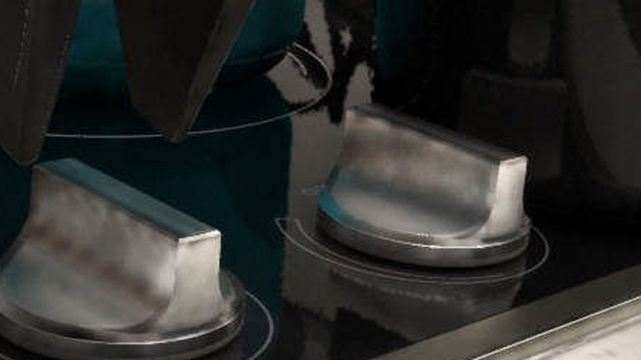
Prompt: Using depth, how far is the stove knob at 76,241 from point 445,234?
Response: It comes to 7 cm.

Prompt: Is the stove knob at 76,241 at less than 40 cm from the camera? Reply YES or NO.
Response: YES

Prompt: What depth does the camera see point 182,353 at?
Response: Somewhere near 24 cm.

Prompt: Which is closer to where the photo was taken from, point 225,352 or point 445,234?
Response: Point 225,352 is closer to the camera.

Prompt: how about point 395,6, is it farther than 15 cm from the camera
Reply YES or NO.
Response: YES

